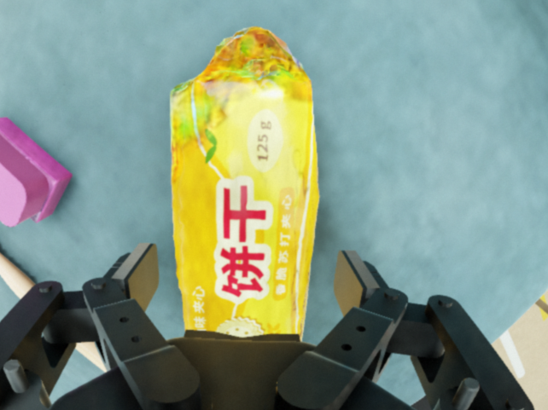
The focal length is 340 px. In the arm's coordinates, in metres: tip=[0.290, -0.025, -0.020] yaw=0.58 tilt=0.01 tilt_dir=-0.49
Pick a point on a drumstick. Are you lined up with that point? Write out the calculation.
Drumstick: at (11, 276)
Going straight down, the gripper lands at: (248, 235)
Error right in the picture ≈ -0.156 m
Error up in the picture ≈ -0.032 m
Picture right, in the arm's axes = (cos(yaw), sin(yaw)) = (cos(0.58), sin(0.58)) = (0.836, 0.548)
Picture up, in the arm's axes = (-sin(yaw), cos(yaw)) = (-0.548, 0.836)
Move = error right * picture right + error up * picture up = -0.156 * (0.836, 0.548) + (-0.032) * (-0.548, 0.836) = (-0.113, -0.112) m
New position = tip + move = (0.290, -0.025) + (-0.113, -0.112) = (0.177, -0.137) m
Length of the move = sqrt((-0.113)^2 + (-0.112)^2) = 0.159 m
Lined up (within 0.02 m)? 0.159 >= 0.02, so no
